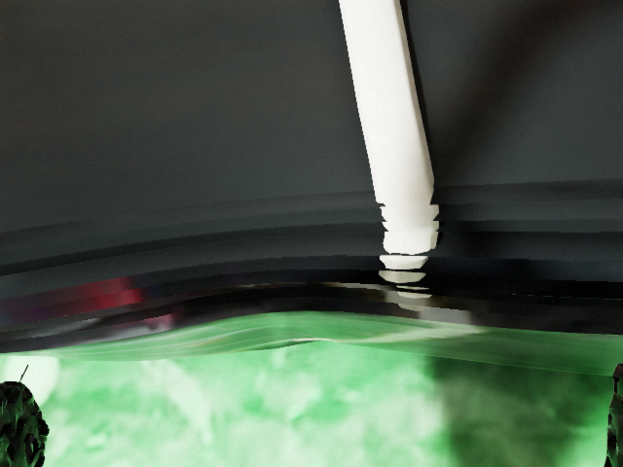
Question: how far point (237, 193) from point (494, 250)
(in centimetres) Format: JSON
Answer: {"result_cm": 3.3}

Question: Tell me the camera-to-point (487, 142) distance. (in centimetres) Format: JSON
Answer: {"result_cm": 6.5}

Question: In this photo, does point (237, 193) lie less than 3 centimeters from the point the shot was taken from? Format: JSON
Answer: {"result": false}

